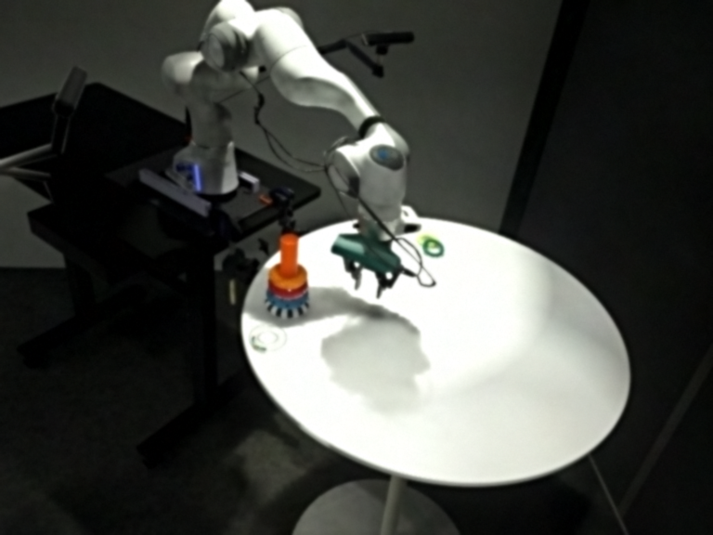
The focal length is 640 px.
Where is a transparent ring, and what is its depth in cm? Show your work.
Pixel: (271, 346)
Endpoints: (248, 338), (286, 338)
Size in pixels = 286 − 248 = 38 px
True size ≈ 8.4 cm
Distance = focal length × true size / size in pixels = 640 × 8.4 / 38 = 141.5 cm
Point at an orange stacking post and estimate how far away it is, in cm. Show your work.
Pixel: (291, 250)
Endpoints: (289, 234), (289, 278)
Size in pixels = 278 − 234 = 44 px
True size ≈ 10.3 cm
Distance = focal length × true size / size in pixels = 640 × 10.3 / 44 = 149.8 cm
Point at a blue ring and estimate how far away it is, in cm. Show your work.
Pixel: (274, 299)
Endpoints: (267, 298), (307, 300)
Size in pixels = √((307 − 267)² + (300 − 298)²) = 40 px
True size ≈ 9.1 cm
Distance = focal length × true size / size in pixels = 640 × 9.1 / 40 = 145.6 cm
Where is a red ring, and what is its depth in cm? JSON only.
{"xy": [285, 292], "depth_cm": 145.4}
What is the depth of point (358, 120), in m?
1.360
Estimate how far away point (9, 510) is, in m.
2.188
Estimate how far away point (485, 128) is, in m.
3.035
